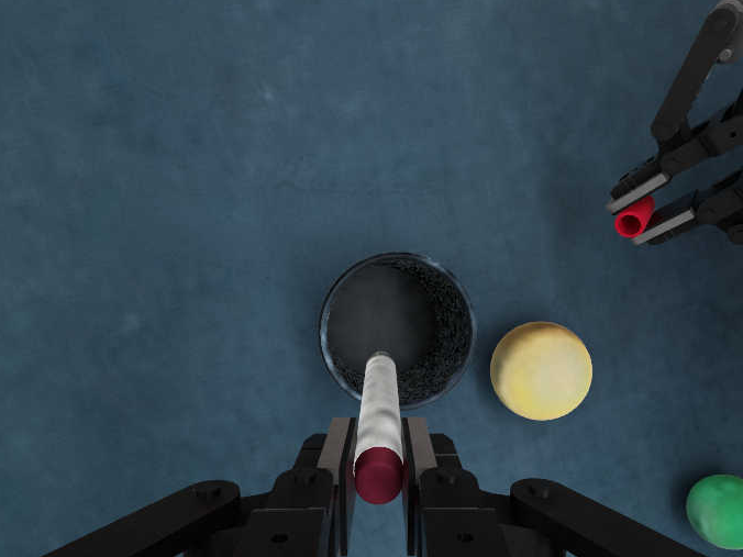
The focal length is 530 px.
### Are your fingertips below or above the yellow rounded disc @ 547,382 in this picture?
below

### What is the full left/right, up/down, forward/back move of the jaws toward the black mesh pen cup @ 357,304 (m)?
left by 0.017 m / up by 0.014 m / forward by 0.224 m

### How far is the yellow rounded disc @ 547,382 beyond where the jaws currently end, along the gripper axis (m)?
around 0.169 m

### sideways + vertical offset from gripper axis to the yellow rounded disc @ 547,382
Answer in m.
right by 0.100 m / down by 0.027 m

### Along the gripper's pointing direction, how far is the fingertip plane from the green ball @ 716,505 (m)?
around 0.198 m

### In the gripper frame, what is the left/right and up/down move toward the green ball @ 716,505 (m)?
right by 0.235 m / down by 0.127 m

